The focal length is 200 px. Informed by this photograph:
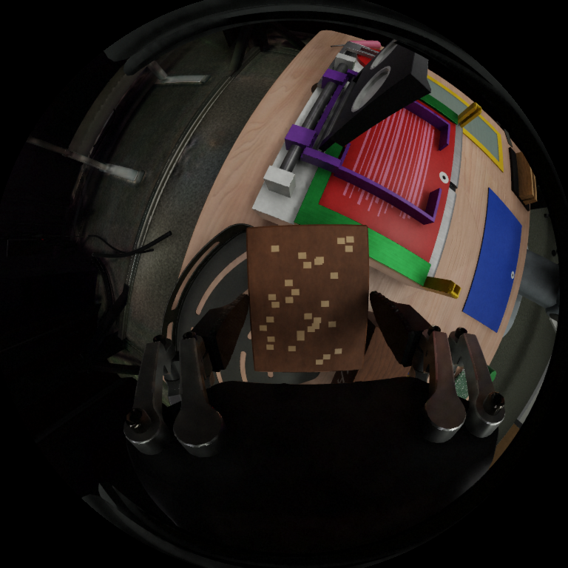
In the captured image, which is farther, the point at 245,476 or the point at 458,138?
the point at 458,138

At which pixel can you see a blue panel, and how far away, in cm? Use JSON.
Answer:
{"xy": [494, 304], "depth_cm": 22.5}

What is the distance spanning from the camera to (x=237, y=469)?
0.087 feet

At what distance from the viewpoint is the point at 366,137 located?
165 mm

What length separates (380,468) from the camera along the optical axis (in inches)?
0.95

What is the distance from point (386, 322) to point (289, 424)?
79 mm

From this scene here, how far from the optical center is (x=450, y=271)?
0.231 meters

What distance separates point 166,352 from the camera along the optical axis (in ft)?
0.208

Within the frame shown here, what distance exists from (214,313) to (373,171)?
0.194m

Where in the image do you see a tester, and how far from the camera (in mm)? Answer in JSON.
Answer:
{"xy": [298, 180], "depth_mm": 186}

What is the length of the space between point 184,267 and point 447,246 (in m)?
0.380

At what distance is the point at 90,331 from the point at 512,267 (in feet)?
5.462

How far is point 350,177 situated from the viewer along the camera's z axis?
0.161 metres

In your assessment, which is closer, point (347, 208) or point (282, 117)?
point (347, 208)

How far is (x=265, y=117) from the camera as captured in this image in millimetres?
223

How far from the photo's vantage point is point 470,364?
0.038m

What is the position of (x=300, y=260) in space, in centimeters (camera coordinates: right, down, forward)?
(1.0, -1.5, 12.7)

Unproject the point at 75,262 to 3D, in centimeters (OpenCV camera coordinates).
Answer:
(-126.3, -13.2, 76.3)

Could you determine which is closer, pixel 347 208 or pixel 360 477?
pixel 360 477
